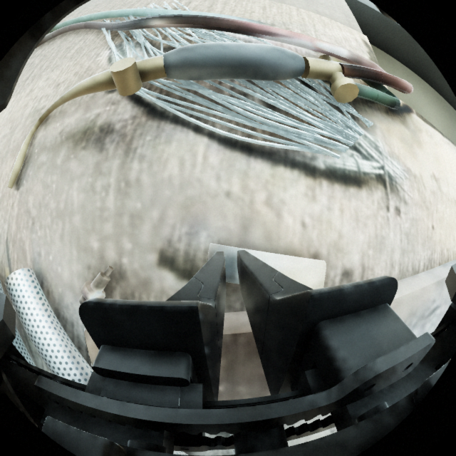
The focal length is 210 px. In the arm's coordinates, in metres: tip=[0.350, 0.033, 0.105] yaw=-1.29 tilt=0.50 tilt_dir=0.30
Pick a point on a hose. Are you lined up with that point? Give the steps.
Hose: pixel (254, 30)
Going straight down, the gripper lands at: (229, 259)
Error right in the picture: about 0.032 m
Error up in the picture: about 0.196 m
Picture right, in the arm's axes = (cos(yaw), sin(yaw)) = (cos(-1.29), sin(-1.29)) = (0.277, -0.961)
Picture up, in the arm's axes = (-sin(yaw), cos(yaw)) = (0.961, 0.277)
Move = error right * picture right + error up * picture up = 0.032 * (0.277, -0.961) + 0.196 * (0.961, 0.277) = (0.197, 0.024) m
Goal = tip + move = (0.350, 0.033) + (0.197, 0.024) = (0.547, 0.057) m
Length of the move = sqrt(0.197^2 + 0.024^2) = 0.198 m
Lined up (within 0.02 m)? 0.198 >= 0.02, so no
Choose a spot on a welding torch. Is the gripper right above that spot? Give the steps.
Welding torch: pixel (240, 65)
Going straight down, the gripper lands at: (229, 259)
Error right in the picture: about 0.014 m
Error up in the picture: about 0.140 m
Picture right, in the arm's axes = (cos(yaw), sin(yaw)) = (cos(-1.29), sin(-1.29)) = (0.277, -0.961)
Picture up, in the arm's axes = (-sin(yaw), cos(yaw)) = (0.961, 0.277)
Move = error right * picture right + error up * picture up = 0.014 * (0.277, -0.961) + 0.140 * (0.961, 0.277) = (0.138, 0.025) m
Goal = tip + move = (0.350, 0.033) + (0.138, 0.025) = (0.488, 0.058) m
Length of the move = sqrt(0.138^2 + 0.025^2) = 0.140 m
Lined up (within 0.02 m)? 0.140 >= 0.02, so no
